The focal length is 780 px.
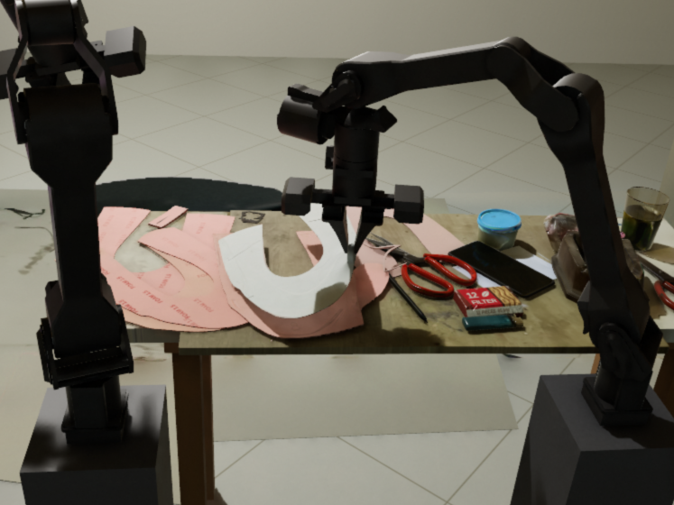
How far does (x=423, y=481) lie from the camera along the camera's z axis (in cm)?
166.0

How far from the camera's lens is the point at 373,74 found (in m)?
0.904

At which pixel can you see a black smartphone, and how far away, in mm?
(513, 278), 1213 mm

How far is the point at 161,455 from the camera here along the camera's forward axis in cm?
89.7

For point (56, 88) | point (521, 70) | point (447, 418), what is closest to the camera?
point (56, 88)

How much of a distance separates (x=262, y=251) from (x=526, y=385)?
1028mm

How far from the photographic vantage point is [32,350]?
1.973 m

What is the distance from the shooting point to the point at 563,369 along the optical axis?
6.671 feet

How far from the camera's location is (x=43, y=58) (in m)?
0.873

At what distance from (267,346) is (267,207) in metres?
1.545

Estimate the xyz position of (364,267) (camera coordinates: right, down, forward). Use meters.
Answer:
(0.044, 0.023, 1.214)

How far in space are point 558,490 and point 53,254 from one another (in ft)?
6.084

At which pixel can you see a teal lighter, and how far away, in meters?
[505, 319], 1.103 meters

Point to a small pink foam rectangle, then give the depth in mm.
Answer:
[164,217], 1333 mm

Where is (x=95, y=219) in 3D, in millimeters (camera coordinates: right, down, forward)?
(-227, -31, 733)

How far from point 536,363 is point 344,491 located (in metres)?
0.694

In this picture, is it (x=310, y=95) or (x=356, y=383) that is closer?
(x=310, y=95)

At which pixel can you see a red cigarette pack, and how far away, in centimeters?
[475,297], 113.9 centimeters

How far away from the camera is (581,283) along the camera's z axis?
1168 millimetres

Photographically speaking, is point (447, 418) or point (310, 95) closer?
point (310, 95)

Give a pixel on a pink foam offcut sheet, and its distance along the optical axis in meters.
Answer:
[203, 312], 1.089 meters

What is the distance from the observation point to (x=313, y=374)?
6.407 ft
